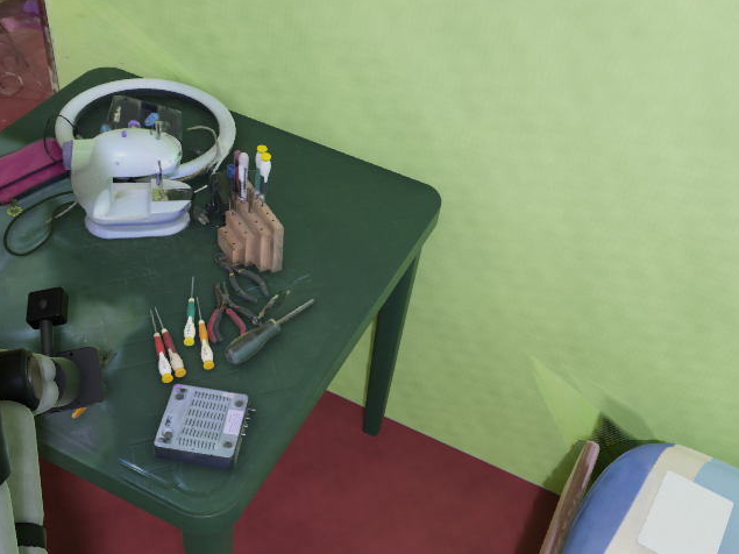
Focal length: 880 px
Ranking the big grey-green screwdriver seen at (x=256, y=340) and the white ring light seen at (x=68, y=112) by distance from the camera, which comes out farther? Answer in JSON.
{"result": "white ring light"}
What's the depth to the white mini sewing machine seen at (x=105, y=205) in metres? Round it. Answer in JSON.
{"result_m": 1.3}
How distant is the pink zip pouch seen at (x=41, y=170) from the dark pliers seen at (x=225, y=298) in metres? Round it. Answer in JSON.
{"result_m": 0.4}
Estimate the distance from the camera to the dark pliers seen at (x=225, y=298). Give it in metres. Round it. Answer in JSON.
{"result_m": 1.3}
